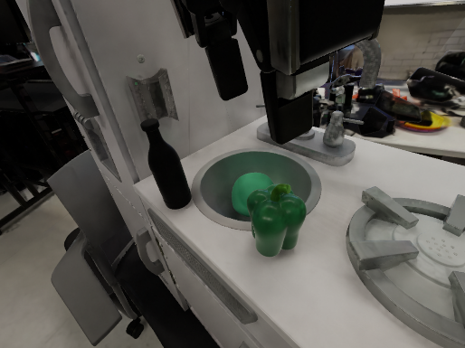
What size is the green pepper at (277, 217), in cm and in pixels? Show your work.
Physical size: about 5.9 cm
Edges: (269, 185), (287, 250)
Size in pixels = sqrt((287 - 269)^2 + (250 - 185)^2) = 67 px
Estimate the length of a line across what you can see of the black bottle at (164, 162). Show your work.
Physical size: about 3.1 cm
Edges: (150, 168), (179, 158)
Size in pixels = sqrt((179 - 150)^2 + (168 - 158)^2) = 31 px
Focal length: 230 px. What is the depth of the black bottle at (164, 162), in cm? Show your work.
Depth = focal length * physical size / size in pixels = 230 * 3.1 / 31 = 23.0 cm
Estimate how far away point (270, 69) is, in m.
0.081
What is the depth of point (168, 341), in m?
0.510
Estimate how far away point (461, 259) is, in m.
0.168
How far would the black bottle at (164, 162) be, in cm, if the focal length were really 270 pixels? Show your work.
Depth = focal length * physical size / size in pixels = 270 * 3.1 / 31 = 27.0 cm
